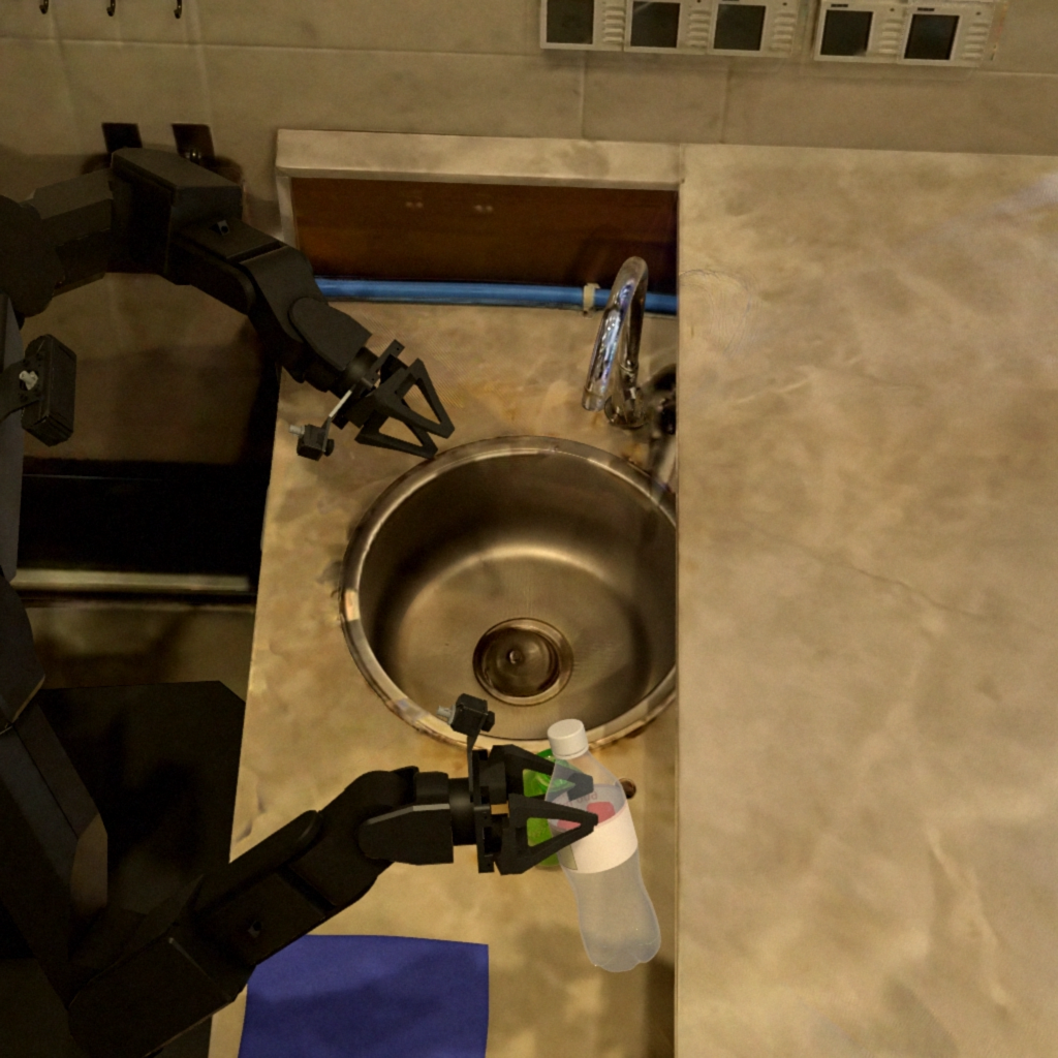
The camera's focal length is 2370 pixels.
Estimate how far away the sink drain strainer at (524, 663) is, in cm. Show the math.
Physical size ≈ 8.2 cm
Opposite edges: (485, 663), (558, 663)
Size in pixels = 558 - 485 = 73 px
Depth = focal length × physical size / size in pixels = 2370 × 8.2 / 73 = 266.2 cm
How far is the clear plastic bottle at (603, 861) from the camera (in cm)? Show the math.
Physical size ≈ 6.4 cm
Opposite edges: (564, 872), (638, 852)
Size in pixels = √((638 - 564)² + (872 - 852)²) = 77 px
Depth = focal length × physical size / size in pixels = 2370 × 6.4 / 77 = 197.0 cm
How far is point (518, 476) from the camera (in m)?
2.658
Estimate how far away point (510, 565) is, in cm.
271.9
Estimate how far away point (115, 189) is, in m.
2.470
